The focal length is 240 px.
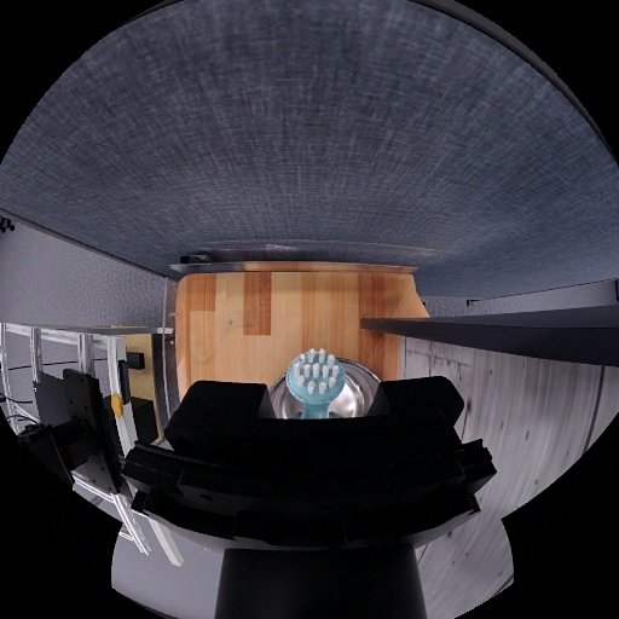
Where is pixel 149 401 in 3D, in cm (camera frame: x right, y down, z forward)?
(-58.6, 33.9, 67.6)

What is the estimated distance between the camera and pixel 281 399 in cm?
22.6

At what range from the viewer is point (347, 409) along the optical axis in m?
0.23

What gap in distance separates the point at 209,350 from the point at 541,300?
162.9cm

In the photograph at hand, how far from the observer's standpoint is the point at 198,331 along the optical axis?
0.755ft

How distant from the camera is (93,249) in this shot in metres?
0.20

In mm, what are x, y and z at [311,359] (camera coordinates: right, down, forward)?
(1, 35, 161)

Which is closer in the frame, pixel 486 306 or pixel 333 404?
pixel 333 404

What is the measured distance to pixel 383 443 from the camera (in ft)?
0.12

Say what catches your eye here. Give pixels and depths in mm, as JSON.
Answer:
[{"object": "light blue brush", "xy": [322, 374], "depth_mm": 159}]

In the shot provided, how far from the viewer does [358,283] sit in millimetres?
242

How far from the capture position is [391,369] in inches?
9.37

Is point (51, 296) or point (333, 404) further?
point (51, 296)

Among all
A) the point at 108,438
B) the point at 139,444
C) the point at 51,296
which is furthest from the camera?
the point at 51,296

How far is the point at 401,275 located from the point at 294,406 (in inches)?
7.19

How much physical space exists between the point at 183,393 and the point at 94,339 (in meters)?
0.19

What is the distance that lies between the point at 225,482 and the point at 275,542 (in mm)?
18

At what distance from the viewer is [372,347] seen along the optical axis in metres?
0.24
